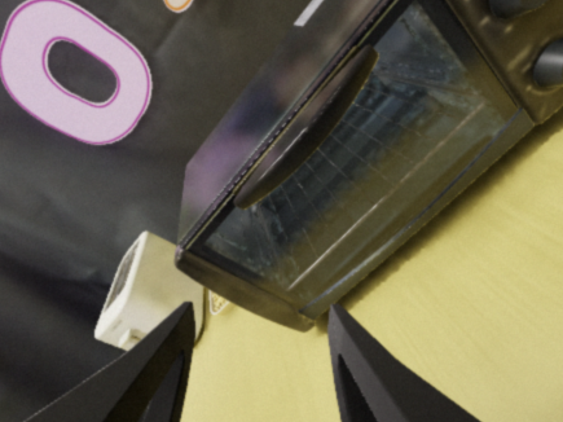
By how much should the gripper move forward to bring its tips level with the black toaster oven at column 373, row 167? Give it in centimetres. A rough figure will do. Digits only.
18

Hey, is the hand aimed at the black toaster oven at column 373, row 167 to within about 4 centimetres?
No

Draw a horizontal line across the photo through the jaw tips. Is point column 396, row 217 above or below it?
Above

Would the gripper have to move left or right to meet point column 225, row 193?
left

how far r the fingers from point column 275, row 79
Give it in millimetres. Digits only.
282

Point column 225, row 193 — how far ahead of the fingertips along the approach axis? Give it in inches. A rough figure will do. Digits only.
6

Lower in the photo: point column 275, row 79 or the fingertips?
The fingertips

